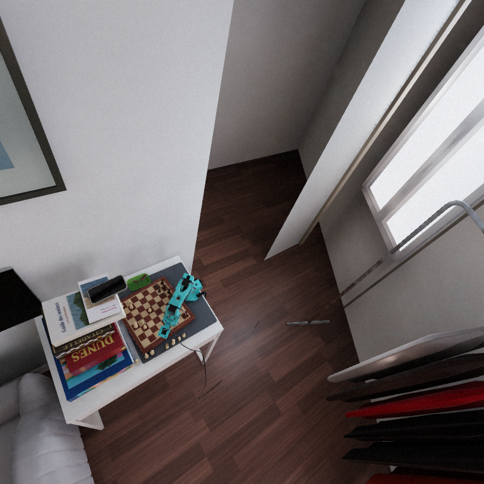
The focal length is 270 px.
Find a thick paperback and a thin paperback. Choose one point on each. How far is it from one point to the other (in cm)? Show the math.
Thick paperback: pixel (72, 312), depth ≈ 99.7 cm
Thin paperback: pixel (108, 311), depth ≈ 101.9 cm
Offset in the image plane ≈ 11.8 cm
Depth offset = 101.9 − 99.7 = 2.2 cm
Distance = √(offset in the image plane² + depth offset²) = √(11.8² + 2.2²) = 12.0 cm
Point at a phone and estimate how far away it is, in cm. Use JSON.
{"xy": [120, 284], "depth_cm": 106.0}
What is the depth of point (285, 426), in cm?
186.9
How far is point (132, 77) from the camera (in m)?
0.733
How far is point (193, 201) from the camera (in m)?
1.299
